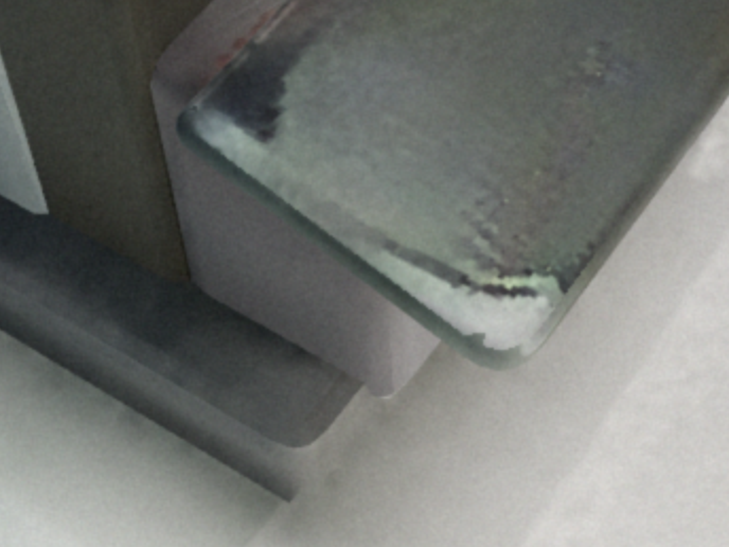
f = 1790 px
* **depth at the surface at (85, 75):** 39 cm
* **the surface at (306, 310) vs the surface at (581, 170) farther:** The surface at (306, 310)
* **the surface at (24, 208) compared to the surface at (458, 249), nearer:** The surface at (458, 249)
